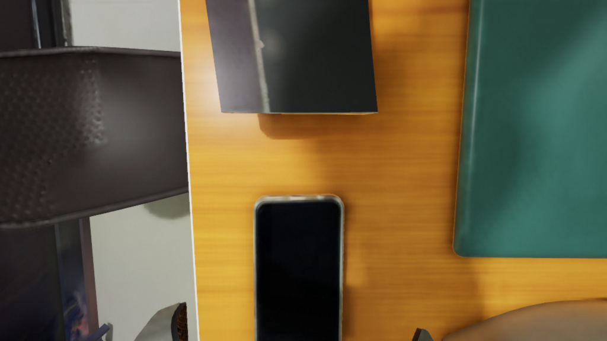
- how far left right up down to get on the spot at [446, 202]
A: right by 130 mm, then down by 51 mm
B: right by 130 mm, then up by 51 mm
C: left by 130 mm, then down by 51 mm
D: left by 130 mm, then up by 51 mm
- B
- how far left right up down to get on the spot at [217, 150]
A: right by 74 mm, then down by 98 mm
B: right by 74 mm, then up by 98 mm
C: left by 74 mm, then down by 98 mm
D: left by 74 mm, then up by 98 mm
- D
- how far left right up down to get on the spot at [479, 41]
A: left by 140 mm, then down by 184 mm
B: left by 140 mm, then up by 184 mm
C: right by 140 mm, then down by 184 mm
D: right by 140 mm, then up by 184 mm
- D
